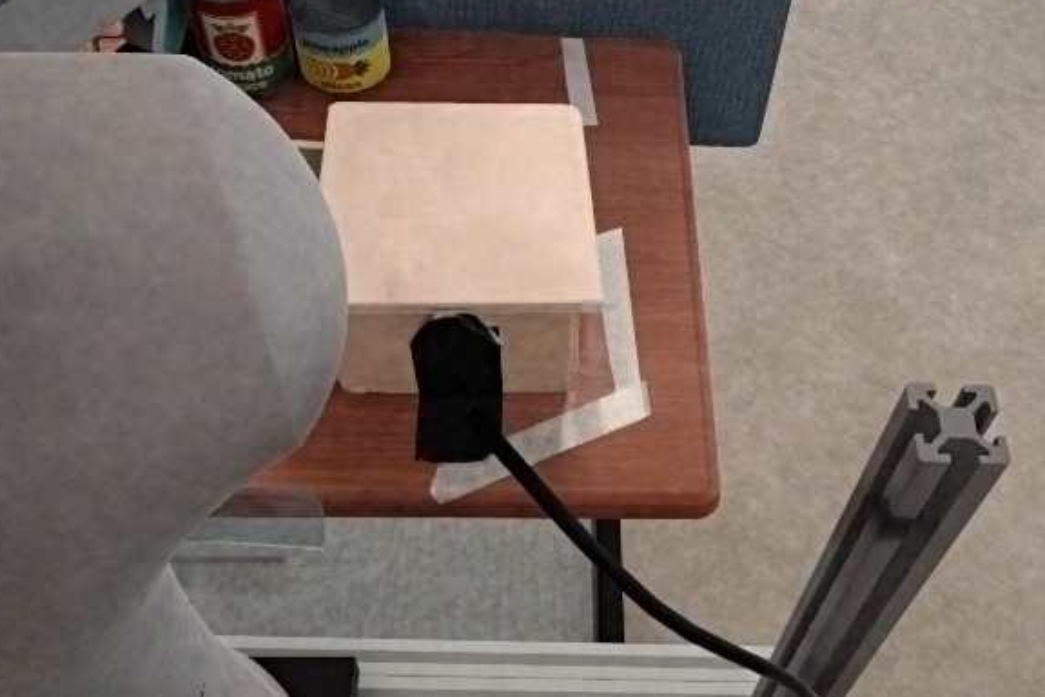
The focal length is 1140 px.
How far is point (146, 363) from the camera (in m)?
0.216
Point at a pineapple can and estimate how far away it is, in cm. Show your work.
Location: (351, 26)
Endpoints: (295, 40), (386, 29)
Apparent size = sqrt((386 - 295)^2 + (40 - 29)^2) = 92 px
Actual size ≈ 6.2 cm
Depth = focal length * actual size / apparent size = 1140 * 6.2 / 92 = 76.8 cm
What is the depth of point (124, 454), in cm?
22.2
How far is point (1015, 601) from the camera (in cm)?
133.8
